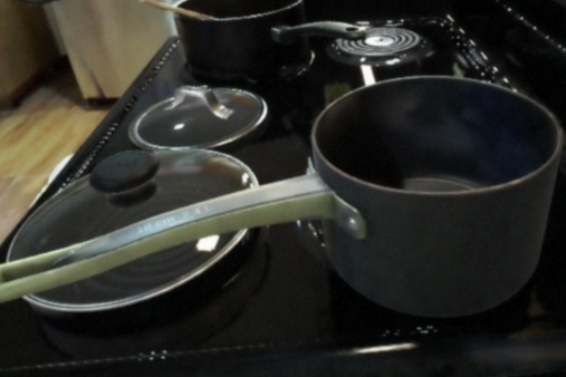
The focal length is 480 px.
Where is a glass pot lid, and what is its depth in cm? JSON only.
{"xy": [217, 110], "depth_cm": 60.7}
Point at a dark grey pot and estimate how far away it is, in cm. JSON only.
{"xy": [383, 194], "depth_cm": 28.5}
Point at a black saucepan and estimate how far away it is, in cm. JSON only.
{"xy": [275, 30], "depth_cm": 69.9}
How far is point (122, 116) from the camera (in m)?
0.66
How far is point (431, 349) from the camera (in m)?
0.32
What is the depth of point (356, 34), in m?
0.58
